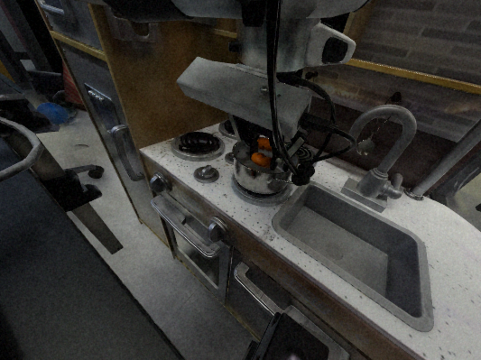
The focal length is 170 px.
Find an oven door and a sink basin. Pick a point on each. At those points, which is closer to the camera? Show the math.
Oven door: at (217, 259), depth ≈ 47.5 cm
Sink basin: at (309, 220), depth ≈ 41.5 cm
Compare the depths: 41.5 < 47.5
Answer: sink basin
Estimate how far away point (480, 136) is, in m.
0.330
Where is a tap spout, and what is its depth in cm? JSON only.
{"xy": [407, 129], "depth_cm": 30.3}
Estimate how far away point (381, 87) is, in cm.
38.5
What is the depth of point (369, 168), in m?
0.497
